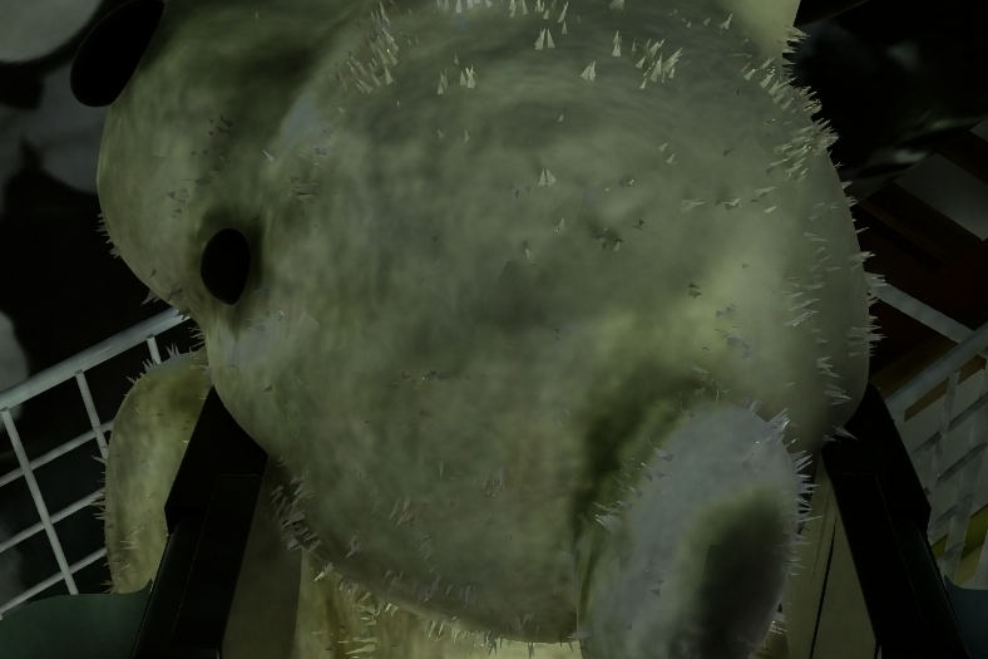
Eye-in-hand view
> What is the remaining forward travel for the fingers to reach the wire shelf located at (982, 343)?
28.5 centimeters
> Give me the range from the camera to the white wire rack located at (11, 399).
48.4 centimeters
> Lateral offset direction of the wire shelf located at (982, 343) relative to the TCP: left or right?
right
> For alignment with the white wire rack located at (11, 399), what lateral step should the arm take?
16.4 centimeters left
